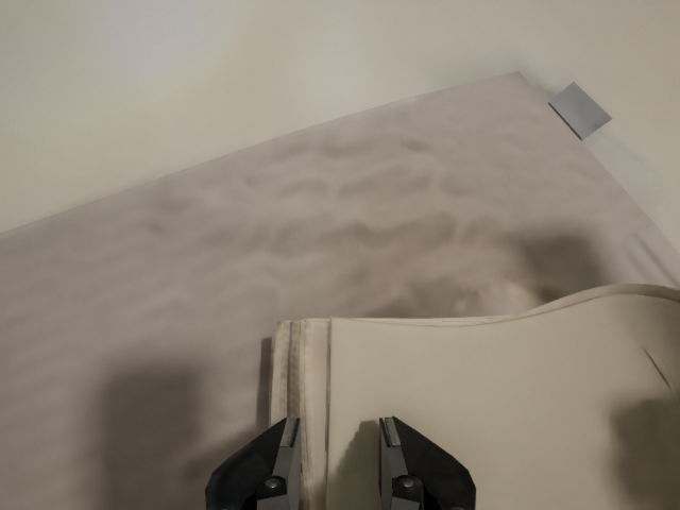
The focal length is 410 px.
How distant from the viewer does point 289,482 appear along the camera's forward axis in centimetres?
11.9

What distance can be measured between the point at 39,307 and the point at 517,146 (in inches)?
12.90

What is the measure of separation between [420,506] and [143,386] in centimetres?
18.2

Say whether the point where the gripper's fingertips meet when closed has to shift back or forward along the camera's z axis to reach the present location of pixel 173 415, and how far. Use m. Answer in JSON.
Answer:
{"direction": "forward", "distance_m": 0.072}

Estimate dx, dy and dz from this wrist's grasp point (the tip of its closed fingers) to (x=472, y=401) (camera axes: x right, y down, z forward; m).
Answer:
(0.056, -0.013, 0.021)

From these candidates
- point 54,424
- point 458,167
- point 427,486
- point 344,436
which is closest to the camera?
point 427,486

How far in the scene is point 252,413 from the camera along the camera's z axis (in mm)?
223

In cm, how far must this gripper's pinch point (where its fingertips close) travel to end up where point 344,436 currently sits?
1.3

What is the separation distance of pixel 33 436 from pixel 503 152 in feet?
1.092

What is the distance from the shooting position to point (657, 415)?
0.168 meters

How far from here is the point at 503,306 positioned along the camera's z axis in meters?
0.244

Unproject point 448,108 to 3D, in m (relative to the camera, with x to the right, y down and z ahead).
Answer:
(0.080, -0.107, 0.303)

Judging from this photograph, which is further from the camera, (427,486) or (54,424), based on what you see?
(54,424)

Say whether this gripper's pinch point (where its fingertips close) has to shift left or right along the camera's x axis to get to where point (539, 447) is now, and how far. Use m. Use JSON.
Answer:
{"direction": "right", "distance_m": 0.080}

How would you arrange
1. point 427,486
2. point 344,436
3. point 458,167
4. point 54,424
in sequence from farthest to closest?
point 458,167
point 54,424
point 344,436
point 427,486

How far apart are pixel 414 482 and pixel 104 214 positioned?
0.834ft

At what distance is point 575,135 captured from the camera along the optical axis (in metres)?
0.295

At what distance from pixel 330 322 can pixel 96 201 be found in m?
0.196

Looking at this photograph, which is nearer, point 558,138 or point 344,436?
point 344,436

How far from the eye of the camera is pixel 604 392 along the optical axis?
0.174m

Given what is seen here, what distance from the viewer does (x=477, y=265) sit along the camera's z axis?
0.830ft

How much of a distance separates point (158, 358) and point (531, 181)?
10.29 inches

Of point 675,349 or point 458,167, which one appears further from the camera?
point 458,167

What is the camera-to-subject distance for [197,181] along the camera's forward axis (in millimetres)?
280

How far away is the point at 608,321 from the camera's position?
185 millimetres

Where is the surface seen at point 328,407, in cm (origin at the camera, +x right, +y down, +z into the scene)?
(-0.5, 6.3, 17.0)

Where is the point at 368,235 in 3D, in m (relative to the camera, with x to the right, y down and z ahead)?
(0.018, -0.012, 0.259)
